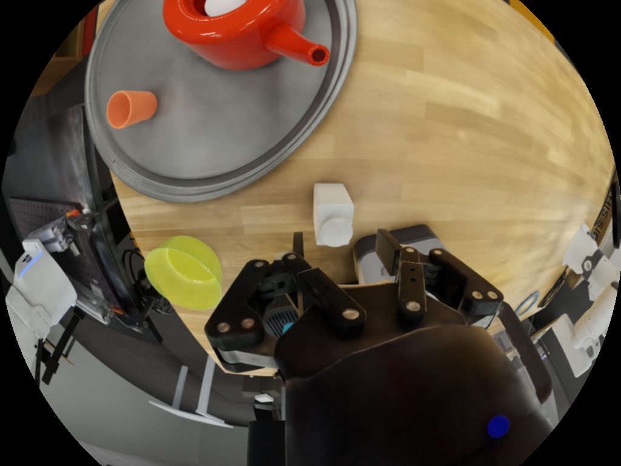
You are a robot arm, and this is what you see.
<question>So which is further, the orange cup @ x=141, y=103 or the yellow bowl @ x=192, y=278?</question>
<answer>Looks like the yellow bowl.</answer>
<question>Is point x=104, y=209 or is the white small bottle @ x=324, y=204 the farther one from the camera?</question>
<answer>That would be point x=104, y=209.</answer>
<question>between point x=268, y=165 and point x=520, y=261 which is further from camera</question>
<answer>Probably point x=520, y=261.</answer>
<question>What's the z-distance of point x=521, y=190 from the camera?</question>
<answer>Roughly 9.6 inches.</answer>
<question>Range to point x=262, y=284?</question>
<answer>About 4.5 inches.</answer>
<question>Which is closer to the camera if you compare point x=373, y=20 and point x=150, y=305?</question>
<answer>Point x=373, y=20 is nearer the lens.</answer>
